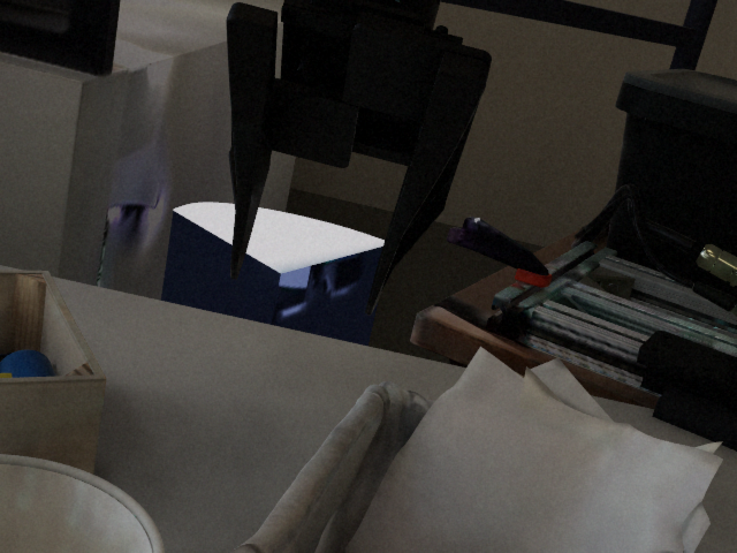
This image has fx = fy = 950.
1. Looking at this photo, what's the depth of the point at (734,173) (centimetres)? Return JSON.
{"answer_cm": 99.2}
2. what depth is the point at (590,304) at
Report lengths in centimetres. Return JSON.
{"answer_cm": 85.4}
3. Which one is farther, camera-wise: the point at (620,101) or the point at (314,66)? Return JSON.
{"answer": "point at (620,101)"}
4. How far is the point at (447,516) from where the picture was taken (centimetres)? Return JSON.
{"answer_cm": 39.6}
